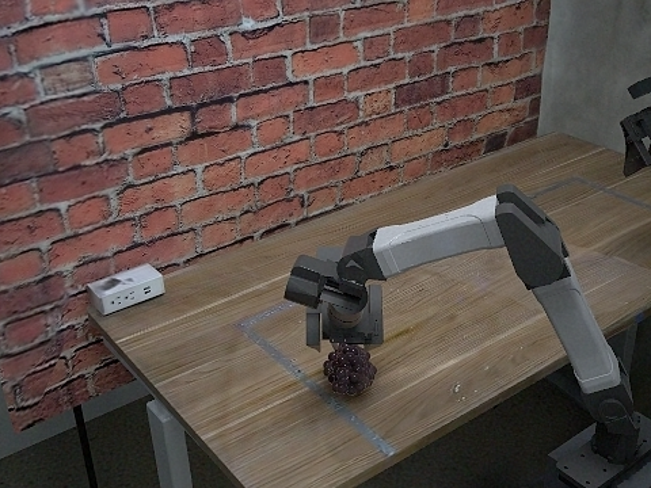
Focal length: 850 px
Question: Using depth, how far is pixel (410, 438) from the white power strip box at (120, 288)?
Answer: 69 centimetres.

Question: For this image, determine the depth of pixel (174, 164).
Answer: 178 centimetres.

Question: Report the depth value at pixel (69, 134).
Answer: 162 centimetres.

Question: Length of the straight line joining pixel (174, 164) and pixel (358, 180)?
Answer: 52 centimetres.

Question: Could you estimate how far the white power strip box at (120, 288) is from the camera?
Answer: 172 centimetres.

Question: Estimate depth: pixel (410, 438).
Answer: 137 centimetres.

